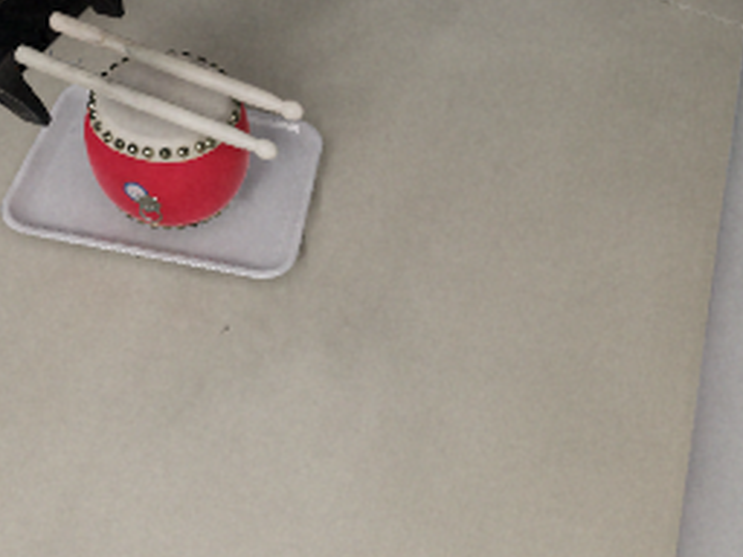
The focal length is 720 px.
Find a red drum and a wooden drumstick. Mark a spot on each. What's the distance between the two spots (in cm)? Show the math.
Red drum: at (120, 140), depth ≈ 55.6 cm
Wooden drumstick: at (27, 53), depth ≈ 57.1 cm
Gap in the image plane ≈ 10.6 cm
Depth gap = 57.1 - 55.6 = 1.5 cm
Total distance = √(gap in the image plane² + depth gap²) = √(10.6² + 1.5²) = 10.7 cm
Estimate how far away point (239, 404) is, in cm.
56.5
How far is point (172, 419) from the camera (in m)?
0.55
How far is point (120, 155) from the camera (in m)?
0.56
